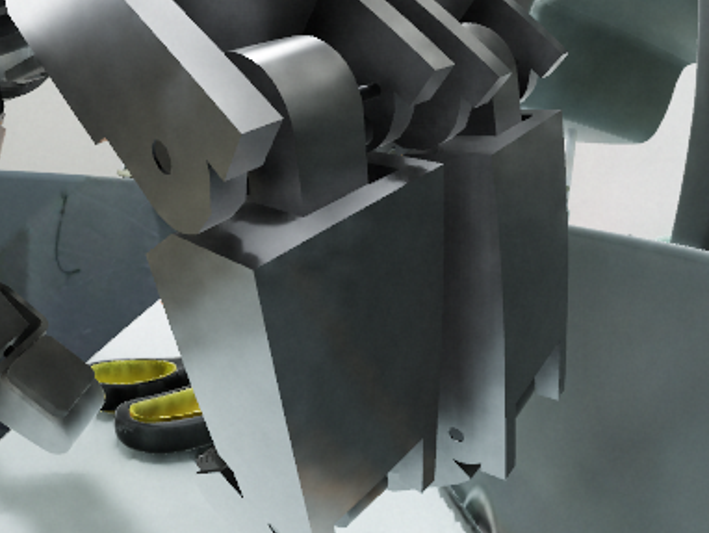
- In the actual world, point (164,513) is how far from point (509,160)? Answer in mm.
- Approximately 136 millimeters.
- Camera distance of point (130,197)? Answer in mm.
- It's 1361 millimeters away.
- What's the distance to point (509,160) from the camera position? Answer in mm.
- 58 millimeters, roughly.
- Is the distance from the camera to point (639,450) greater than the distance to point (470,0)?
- Yes.
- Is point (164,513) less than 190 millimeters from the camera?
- Yes.
